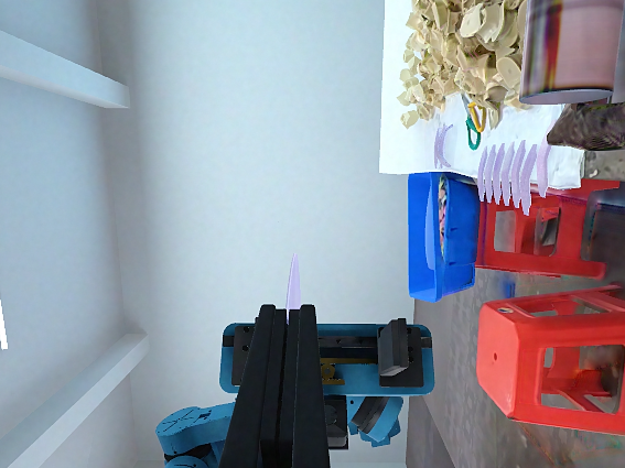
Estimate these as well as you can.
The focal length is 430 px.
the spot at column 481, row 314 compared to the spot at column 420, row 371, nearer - The spot at column 420, row 371.
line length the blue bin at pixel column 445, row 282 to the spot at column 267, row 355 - 1476 mm.
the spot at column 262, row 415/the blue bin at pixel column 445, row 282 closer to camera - The spot at column 262, row 415.
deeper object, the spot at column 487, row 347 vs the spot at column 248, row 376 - The spot at column 487, row 347.
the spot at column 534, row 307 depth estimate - 1497 mm.
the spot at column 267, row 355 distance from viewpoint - 103 mm.
